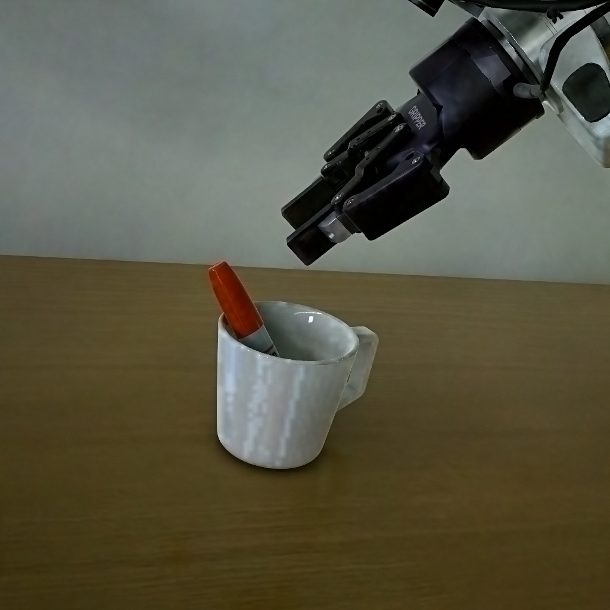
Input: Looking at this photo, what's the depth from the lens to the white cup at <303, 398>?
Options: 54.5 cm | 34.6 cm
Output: 54.5 cm
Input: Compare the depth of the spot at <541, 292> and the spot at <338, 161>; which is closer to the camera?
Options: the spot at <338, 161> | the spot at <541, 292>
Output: the spot at <338, 161>
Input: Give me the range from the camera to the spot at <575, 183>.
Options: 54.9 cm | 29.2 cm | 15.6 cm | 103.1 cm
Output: 103.1 cm
